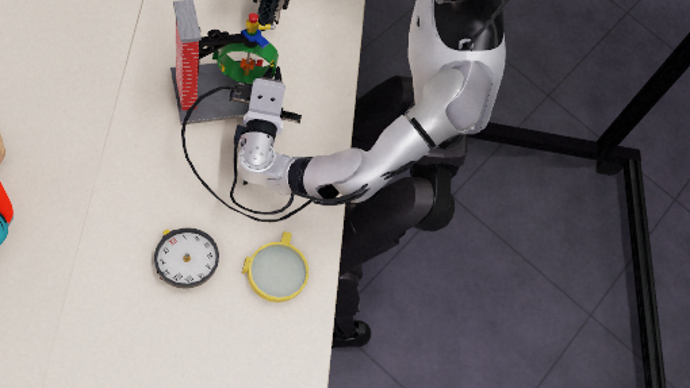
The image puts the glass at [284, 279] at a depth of one hundred thirty-five centimetres.
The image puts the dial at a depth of one hundred thirty-three centimetres.
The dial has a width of ten centimetres.
